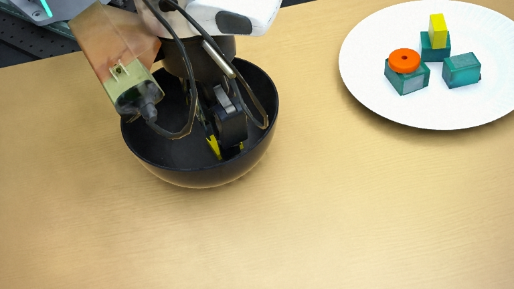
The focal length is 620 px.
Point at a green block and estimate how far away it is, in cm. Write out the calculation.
Pixel: (460, 73)
Endpoints: (441, 74), (481, 65)
Span in pixels = sqrt((481 - 441)^2 + (74 - 65)^2) = 41 px
Physical span ≈ 4.6 cm
Depth = focal length * physical span / span in pixels = 620 * 4.6 / 41 = 69.6 cm
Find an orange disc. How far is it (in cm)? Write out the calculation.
Pixel: (408, 62)
Endpoints: (388, 60), (420, 60)
Span in pixels = 420 - 388 = 32 px
Physical span ≈ 3.6 cm
Depth = focal length * physical span / span in pixels = 620 * 3.6 / 32 = 69.8 cm
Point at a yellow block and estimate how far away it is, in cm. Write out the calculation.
Pixel: (437, 23)
Endpoints: (438, 13), (438, 48)
Span in pixels = 48 - 13 = 35 px
Physical span ≈ 4.2 cm
Depth = focal length * physical span / span in pixels = 620 * 4.2 / 35 = 74.4 cm
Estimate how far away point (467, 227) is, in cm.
60.3
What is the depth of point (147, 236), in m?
0.645
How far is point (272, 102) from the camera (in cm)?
68.7
